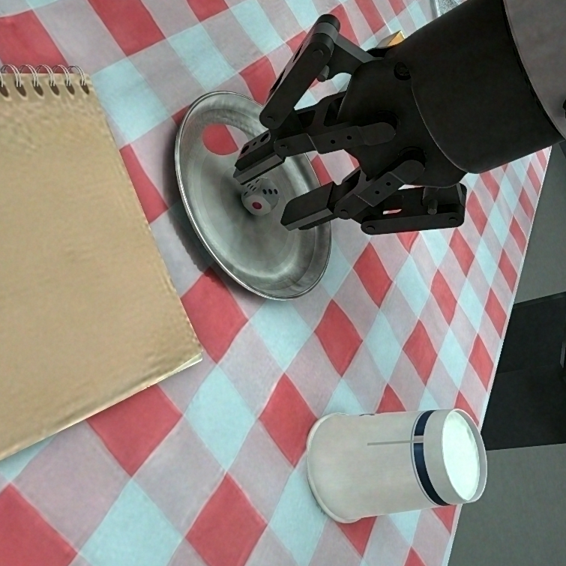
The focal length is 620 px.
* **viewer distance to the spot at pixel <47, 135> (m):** 0.29
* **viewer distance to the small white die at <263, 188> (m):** 0.38
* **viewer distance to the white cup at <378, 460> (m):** 0.35
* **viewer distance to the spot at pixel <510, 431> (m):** 0.88
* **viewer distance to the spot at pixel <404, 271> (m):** 0.53
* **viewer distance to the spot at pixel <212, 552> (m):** 0.31
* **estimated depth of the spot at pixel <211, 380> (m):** 0.34
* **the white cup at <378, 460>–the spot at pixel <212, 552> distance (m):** 0.10
